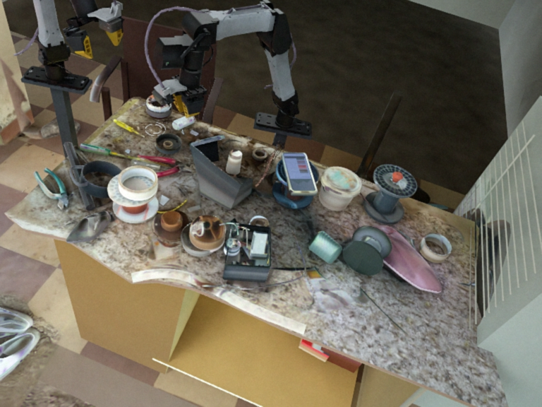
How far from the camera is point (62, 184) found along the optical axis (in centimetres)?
117.5

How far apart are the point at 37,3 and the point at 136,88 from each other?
81.2 cm

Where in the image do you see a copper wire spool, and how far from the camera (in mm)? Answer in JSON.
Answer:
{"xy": [150, 209], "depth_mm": 1181}

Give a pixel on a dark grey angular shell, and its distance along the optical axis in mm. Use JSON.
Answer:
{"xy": [216, 189], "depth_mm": 1224}

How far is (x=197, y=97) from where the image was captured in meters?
1.158

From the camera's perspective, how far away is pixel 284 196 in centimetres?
131.1

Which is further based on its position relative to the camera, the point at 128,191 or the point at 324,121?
the point at 324,121

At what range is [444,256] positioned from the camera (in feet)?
4.054

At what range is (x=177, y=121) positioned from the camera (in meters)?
1.410

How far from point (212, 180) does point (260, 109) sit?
5.983 ft

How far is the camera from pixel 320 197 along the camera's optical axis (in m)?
1.330

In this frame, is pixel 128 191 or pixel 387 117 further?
pixel 387 117

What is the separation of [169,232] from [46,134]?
1.651 meters

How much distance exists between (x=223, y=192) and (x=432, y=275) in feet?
2.042

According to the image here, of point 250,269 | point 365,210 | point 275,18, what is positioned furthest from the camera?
point 365,210

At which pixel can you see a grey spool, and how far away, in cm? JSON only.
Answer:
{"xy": [367, 258], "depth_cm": 113.1}

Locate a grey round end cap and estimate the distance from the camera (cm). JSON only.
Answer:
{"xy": [169, 144], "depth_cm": 137.4}

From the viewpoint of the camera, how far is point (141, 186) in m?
1.134

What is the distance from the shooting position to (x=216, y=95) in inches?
74.11

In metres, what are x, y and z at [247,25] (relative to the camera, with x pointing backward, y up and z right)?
(-1.127, 0.465, -0.062)

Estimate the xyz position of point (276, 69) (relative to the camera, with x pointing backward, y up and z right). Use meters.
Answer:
(-1.305, 0.406, 0.018)

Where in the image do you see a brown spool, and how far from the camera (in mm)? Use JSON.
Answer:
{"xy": [169, 232], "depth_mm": 1145}
